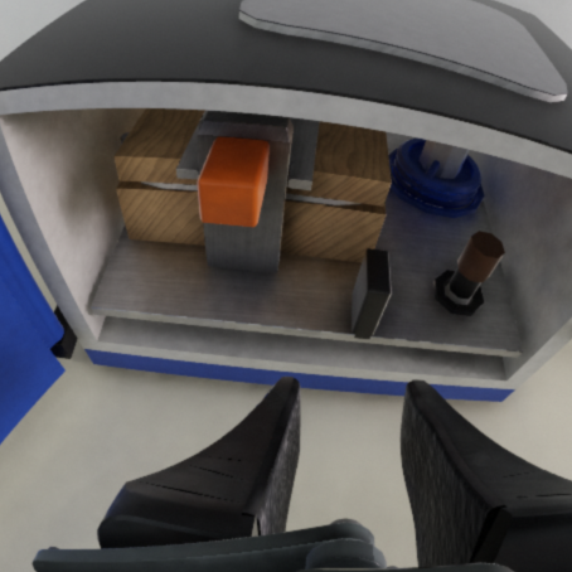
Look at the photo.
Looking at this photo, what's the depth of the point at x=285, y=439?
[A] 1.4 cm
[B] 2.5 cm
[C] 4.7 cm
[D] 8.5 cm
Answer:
[D]
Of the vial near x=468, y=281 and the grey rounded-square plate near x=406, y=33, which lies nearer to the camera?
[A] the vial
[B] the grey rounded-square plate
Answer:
[B]
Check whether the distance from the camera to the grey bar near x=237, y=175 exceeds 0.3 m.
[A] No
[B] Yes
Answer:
[A]
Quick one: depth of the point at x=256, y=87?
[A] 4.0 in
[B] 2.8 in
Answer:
[A]
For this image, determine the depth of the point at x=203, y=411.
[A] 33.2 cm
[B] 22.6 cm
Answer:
[B]
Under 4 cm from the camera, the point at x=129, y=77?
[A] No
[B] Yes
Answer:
[A]
